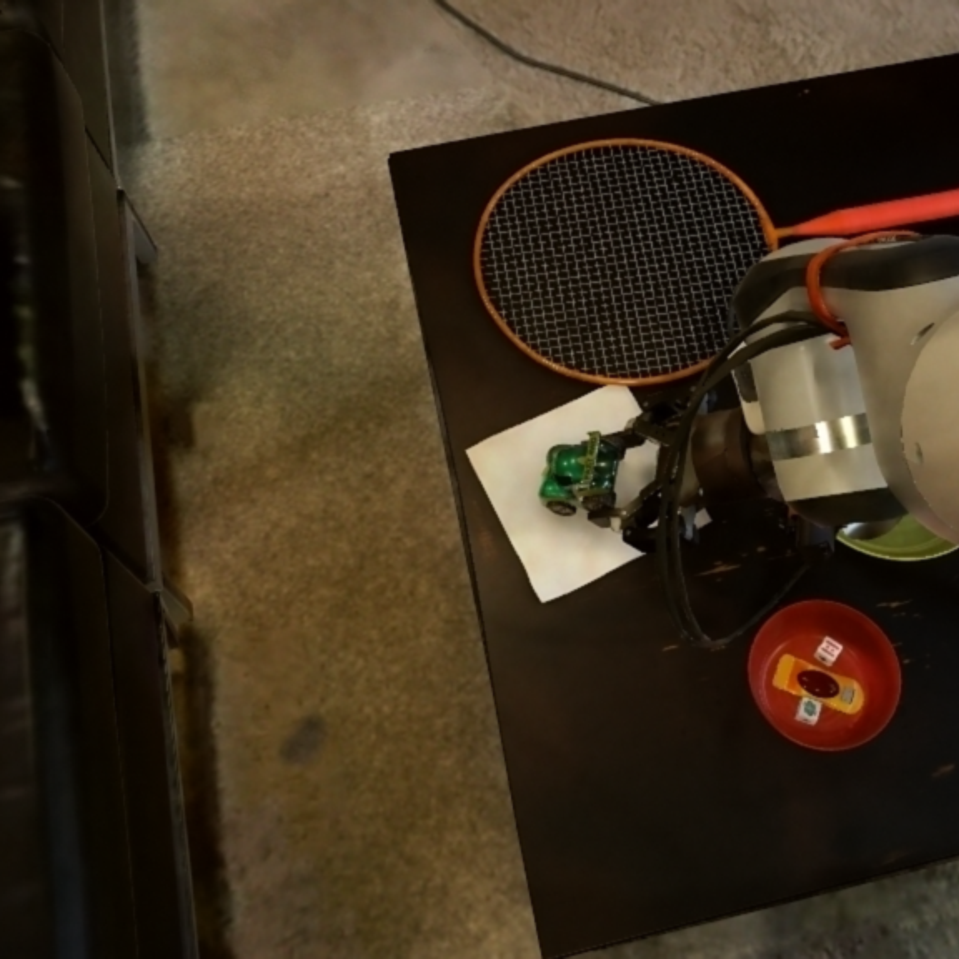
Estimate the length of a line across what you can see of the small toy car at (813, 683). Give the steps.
Real size ≈ 7.3 cm
Endpoints: (777, 669), (862, 702)
Apparent size = √((862 − 777)² + (702 − 669)²) = 91 px
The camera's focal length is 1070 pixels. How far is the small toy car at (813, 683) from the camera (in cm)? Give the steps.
Depth = focal length × real size ÷ apparent size = 1070 × 7.3 ÷ 91 = 85.8 cm
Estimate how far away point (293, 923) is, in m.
1.170
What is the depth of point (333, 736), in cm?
125.7
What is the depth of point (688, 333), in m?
1.027
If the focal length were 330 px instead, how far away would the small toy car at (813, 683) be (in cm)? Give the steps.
Depth = focal length × real size ÷ apparent size = 330 × 7.3 ÷ 91 = 26.5 cm
